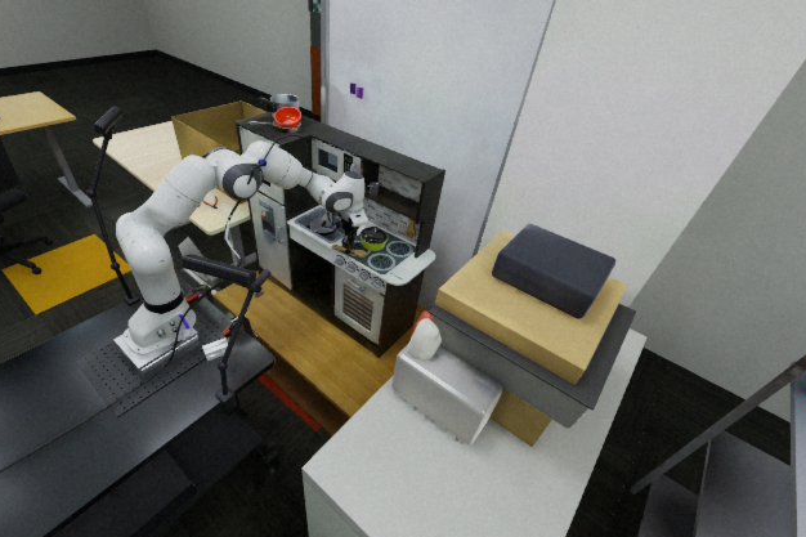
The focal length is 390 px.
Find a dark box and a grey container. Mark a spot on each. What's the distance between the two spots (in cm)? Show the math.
Dark box: pixel (573, 282), depth ~ 75.1 cm
Grey container: pixel (465, 403), depth ~ 78.8 cm
Offset across the image ~ 31.2 cm
Depth offset = 78.8 - 75.1 = 3.7 cm
Total distance = sqrt(offset across the image**2 + depth offset**2) = sqrt(31.2**2 + 3.7**2) = 31.4 cm
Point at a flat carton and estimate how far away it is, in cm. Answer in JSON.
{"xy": [552, 327], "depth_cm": 75.5}
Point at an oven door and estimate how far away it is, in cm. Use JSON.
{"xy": [354, 309], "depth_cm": 186.8}
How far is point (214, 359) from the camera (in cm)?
135.6
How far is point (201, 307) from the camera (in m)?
1.540
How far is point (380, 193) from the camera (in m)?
1.675
